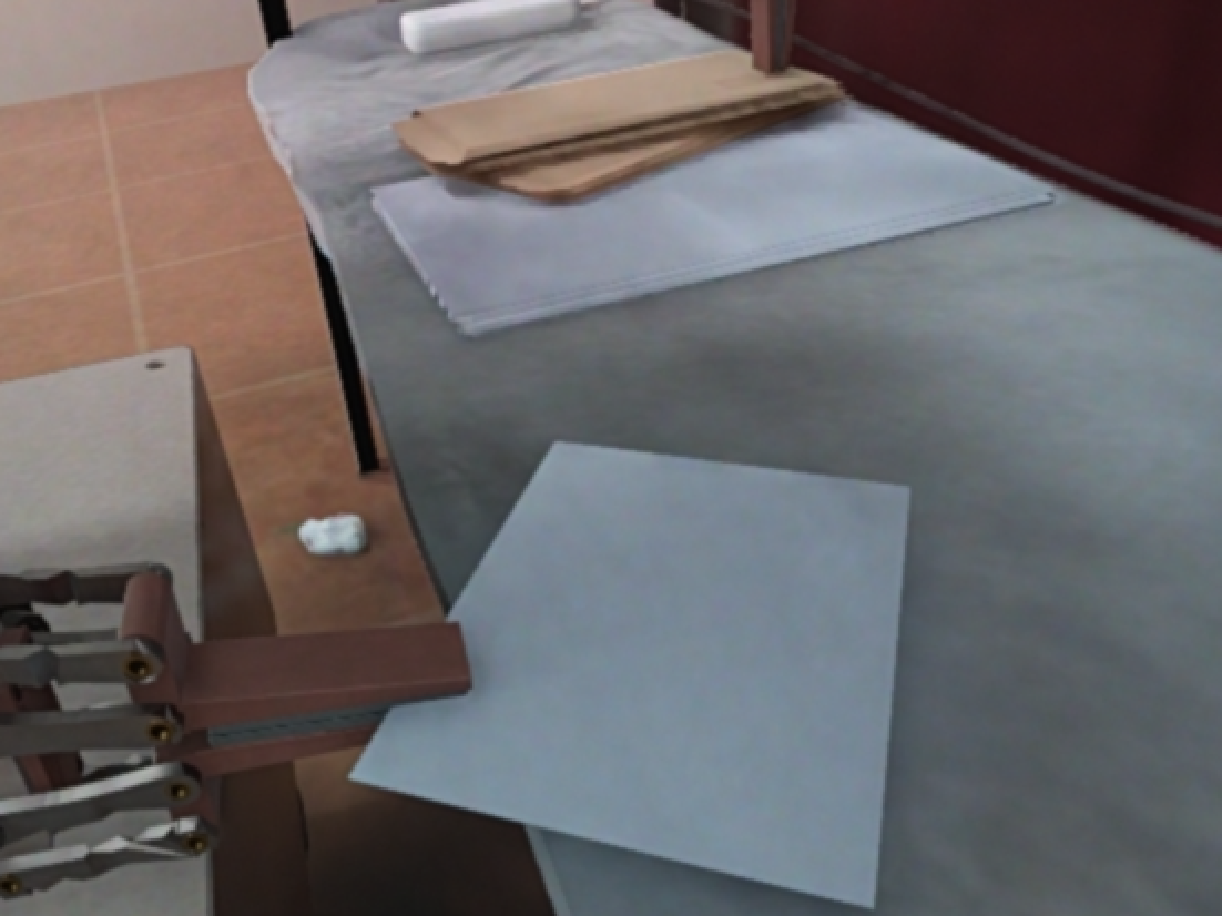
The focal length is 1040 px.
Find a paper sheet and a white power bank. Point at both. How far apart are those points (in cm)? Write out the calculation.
Paper sheet: at (721, 684), depth ~ 23.6 cm
White power bank: at (418, 38), depth ~ 89.1 cm
Gap across the image ~ 51.7 cm
Depth gap = 89.1 - 23.6 = 65.5 cm
Distance = sqrt(gap across the image**2 + depth gap**2) = sqrt(51.7**2 + 65.5**2) = 83.4 cm
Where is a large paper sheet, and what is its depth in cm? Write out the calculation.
Position in the image: (517, 240)
Edges: (412, 253), (946, 146)
Size in pixels = sqrt((946 - 412)**2 + (253 - 146)**2) = 545 px
Physical size ~ 29.7 cm
Distance = focal length * physical size / size in pixels = 1040 * 29.7 / 545 = 56.7 cm
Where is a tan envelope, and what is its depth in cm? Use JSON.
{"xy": [586, 163], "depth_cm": 58.6}
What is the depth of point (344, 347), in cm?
114.7
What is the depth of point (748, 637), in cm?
24.8
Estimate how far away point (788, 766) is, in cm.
21.5
